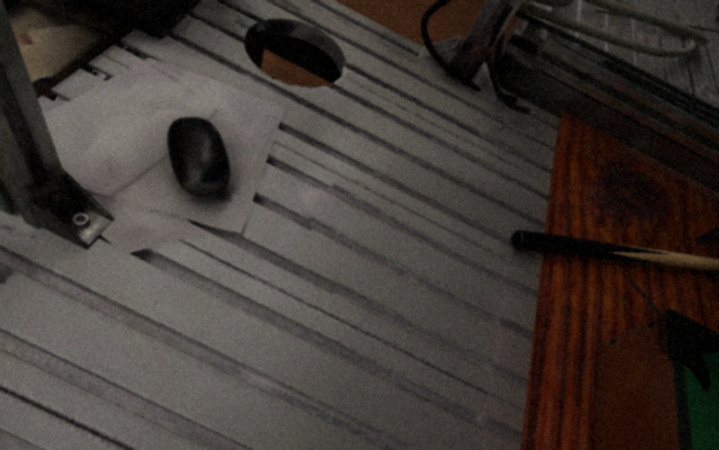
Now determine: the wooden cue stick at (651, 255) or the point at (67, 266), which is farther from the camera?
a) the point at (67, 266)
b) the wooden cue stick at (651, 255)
b) the wooden cue stick at (651, 255)
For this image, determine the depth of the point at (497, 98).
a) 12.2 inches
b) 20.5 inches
b) 20.5 inches
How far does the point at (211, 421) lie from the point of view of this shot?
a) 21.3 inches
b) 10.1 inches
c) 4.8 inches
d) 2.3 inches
b) 10.1 inches
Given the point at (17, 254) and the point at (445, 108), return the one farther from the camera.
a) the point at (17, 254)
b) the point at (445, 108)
b) the point at (445, 108)
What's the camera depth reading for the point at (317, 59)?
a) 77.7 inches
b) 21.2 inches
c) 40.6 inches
b) 21.2 inches
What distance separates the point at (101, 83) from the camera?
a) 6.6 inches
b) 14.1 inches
b) 14.1 inches
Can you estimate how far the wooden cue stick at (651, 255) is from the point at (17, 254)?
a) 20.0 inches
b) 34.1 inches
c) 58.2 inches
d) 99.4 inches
a) 20.0 inches
